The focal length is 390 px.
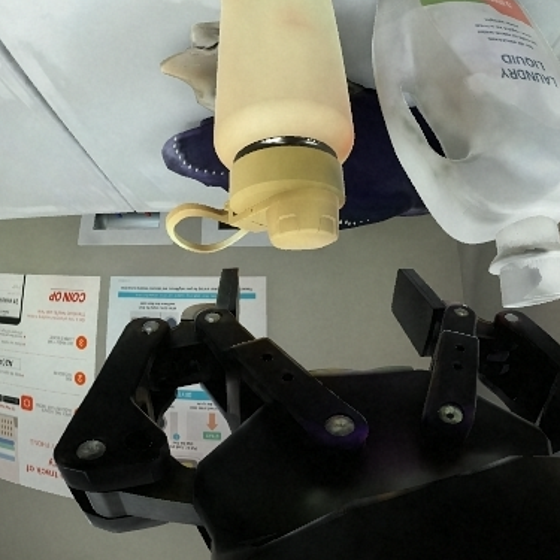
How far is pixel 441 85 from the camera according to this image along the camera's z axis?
0.897 feet

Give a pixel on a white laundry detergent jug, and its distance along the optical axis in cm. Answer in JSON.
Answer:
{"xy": [463, 30], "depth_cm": 25.3}

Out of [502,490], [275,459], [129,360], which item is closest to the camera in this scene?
[502,490]

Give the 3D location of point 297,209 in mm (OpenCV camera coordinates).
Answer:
(10, -37, 205)

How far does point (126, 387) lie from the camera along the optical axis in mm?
85

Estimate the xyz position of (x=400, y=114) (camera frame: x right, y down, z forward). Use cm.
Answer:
(9.7, -12.9, 28.0)

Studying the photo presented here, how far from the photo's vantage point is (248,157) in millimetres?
209

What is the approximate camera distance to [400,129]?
27.9cm

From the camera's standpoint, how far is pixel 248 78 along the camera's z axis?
0.671 ft

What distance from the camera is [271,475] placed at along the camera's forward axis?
0.227ft

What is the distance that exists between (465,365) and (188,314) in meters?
0.086

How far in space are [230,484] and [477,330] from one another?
0.098 m

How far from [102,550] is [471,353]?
3.644 feet

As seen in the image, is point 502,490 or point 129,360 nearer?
point 502,490

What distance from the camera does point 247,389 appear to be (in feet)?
0.322

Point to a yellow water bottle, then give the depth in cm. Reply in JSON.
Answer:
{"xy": [297, 93], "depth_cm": 19.8}

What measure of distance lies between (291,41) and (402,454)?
0.223 m

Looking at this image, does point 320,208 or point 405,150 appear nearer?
point 320,208

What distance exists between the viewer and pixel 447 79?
0.265m
